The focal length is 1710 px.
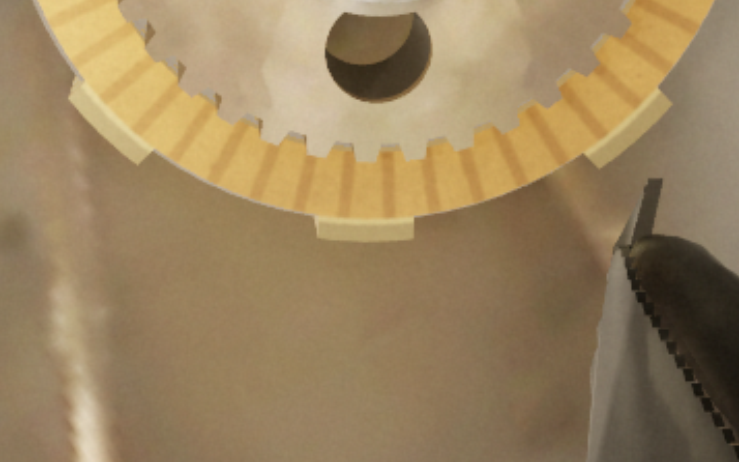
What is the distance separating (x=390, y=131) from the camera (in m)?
0.27

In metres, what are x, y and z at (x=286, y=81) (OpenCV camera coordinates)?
(-0.013, -0.023, 0.264)

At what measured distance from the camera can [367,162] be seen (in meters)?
0.28

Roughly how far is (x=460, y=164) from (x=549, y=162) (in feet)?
0.05

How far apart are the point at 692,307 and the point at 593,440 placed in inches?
0.61

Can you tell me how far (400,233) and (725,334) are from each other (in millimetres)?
204

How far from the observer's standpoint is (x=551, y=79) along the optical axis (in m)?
0.27

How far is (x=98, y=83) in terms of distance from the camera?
0.882 feet

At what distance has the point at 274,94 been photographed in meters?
0.27

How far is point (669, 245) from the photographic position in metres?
0.09

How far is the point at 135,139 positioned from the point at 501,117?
0.06 m

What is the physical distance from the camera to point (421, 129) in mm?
269

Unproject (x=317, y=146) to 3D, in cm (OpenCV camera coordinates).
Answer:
(-0.8, -1.3, 26.8)

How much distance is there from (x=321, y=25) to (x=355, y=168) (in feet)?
0.09

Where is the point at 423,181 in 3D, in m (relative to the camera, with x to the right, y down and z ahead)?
(0.009, -0.008, 0.279)

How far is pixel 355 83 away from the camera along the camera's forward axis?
10.91 inches

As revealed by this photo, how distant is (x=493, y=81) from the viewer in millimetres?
267
